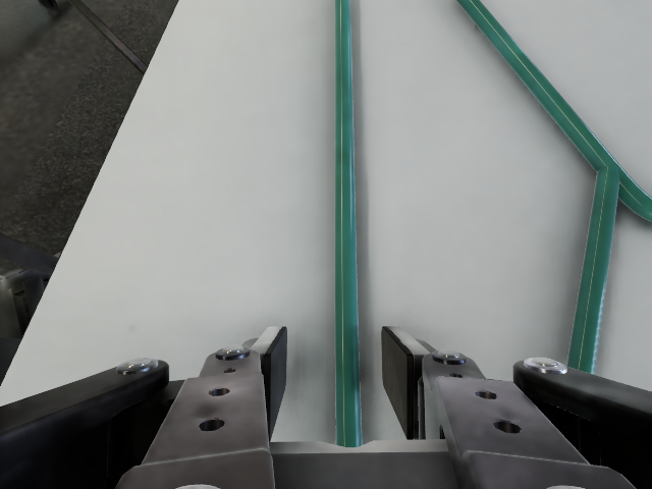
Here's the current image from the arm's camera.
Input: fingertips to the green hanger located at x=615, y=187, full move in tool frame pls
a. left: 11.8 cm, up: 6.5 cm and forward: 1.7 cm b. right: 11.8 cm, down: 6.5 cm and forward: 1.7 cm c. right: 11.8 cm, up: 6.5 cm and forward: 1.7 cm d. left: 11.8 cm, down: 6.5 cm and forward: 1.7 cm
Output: c
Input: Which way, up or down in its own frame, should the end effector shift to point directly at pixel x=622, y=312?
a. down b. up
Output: b
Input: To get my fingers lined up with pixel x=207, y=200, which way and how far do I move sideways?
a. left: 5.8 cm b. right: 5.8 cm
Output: a
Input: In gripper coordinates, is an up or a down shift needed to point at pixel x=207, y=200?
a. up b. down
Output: a
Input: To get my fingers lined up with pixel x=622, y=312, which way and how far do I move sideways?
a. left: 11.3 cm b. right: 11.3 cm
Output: b
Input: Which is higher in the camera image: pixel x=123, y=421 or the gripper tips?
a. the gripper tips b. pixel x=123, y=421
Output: a
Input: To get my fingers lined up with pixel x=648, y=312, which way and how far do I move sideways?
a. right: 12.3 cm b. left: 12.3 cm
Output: a
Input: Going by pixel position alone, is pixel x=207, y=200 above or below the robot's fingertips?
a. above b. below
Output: a
